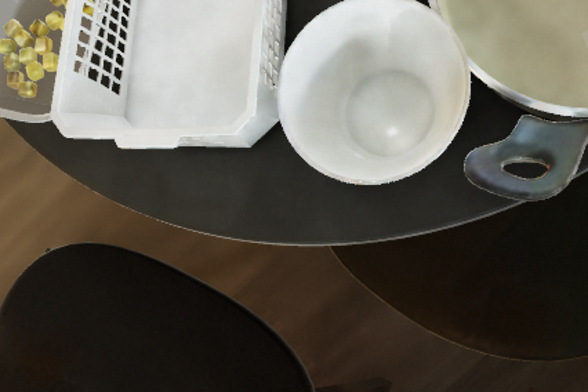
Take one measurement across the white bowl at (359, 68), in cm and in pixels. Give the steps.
Physical size: about 15.6 cm
Edge pixels: (277, 89), (470, 89)
Apparent size = 470 - 277 = 193 px
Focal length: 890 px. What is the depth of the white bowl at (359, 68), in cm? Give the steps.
Distance from the camera = focal length * physical size / apparent size = 890 * 15.6 / 193 = 71.9 cm
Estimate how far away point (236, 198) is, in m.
0.802
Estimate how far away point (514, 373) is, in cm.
142.1
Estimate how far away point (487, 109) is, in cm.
77.6
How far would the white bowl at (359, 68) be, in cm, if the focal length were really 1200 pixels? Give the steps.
Distance from the camera = focal length * physical size / apparent size = 1200 * 15.6 / 193 = 97.0 cm
